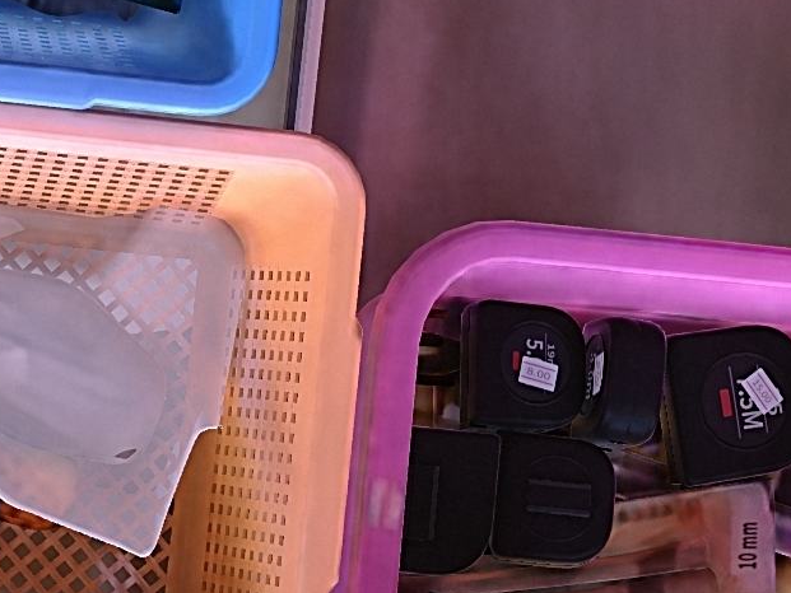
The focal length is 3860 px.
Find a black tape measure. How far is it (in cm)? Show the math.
Position in the image: (520, 388)
Edge pixels: (461, 365), (585, 368)
Span in pixels = √((585 - 461)² + (368 - 365)²) = 124 px
Real span ≈ 7.0 cm
Distance = focal length · real span / span in pixels = 3860 · 7.0 / 124 = 217.9 cm
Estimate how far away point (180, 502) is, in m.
1.859
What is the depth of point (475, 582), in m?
2.150
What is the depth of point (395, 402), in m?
1.869
